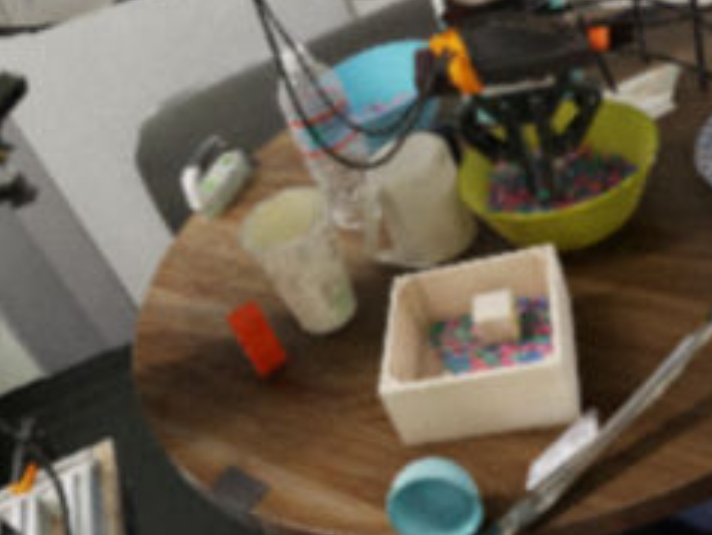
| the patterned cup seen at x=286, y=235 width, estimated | 70mm |
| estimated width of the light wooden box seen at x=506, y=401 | 141mm |
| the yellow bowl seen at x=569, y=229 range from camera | 758mm |
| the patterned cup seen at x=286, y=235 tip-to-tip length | 134mm |
